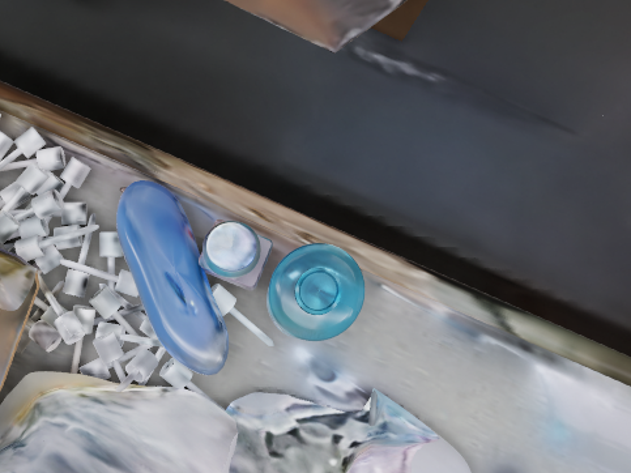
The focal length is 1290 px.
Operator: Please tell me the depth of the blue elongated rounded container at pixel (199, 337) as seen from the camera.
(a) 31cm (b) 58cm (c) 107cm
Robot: (c) 107cm
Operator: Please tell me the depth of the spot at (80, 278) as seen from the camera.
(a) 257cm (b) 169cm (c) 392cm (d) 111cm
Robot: (d) 111cm
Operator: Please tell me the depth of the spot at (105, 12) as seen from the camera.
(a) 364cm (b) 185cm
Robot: (b) 185cm
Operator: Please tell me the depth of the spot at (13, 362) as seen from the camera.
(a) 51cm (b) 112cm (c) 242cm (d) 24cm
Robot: (b) 112cm
